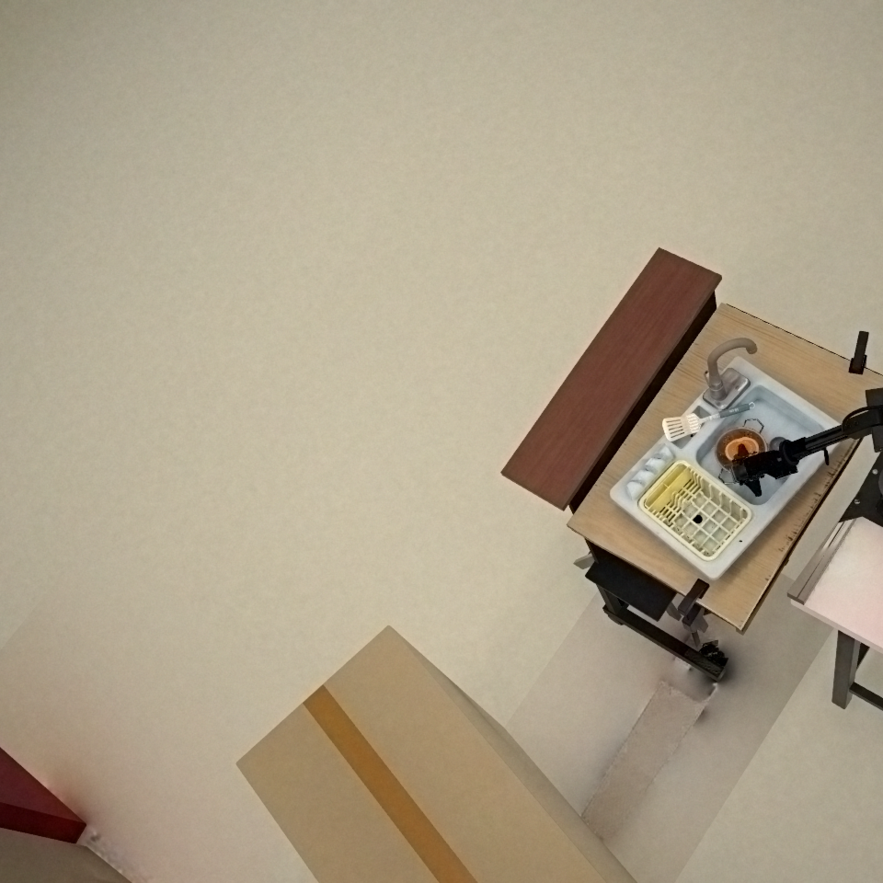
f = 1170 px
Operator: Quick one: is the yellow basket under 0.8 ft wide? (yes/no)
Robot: yes
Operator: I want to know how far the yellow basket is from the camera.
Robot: 7.3 ft
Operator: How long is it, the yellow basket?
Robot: 0.6 ft
